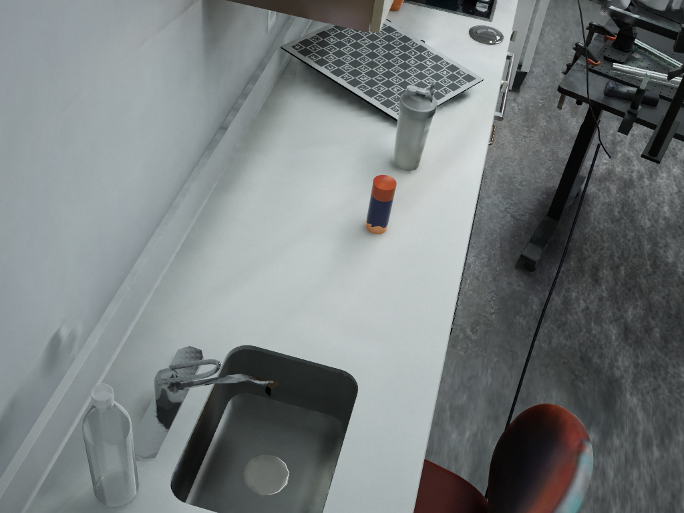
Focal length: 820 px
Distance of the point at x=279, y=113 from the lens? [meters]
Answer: 2.19 m
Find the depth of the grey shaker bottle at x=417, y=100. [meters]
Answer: 1.93 m
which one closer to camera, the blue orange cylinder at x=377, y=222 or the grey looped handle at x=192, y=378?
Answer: The grey looped handle
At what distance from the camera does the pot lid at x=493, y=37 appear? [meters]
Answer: 2.58 m
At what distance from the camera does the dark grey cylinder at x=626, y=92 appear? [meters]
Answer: 2.57 m
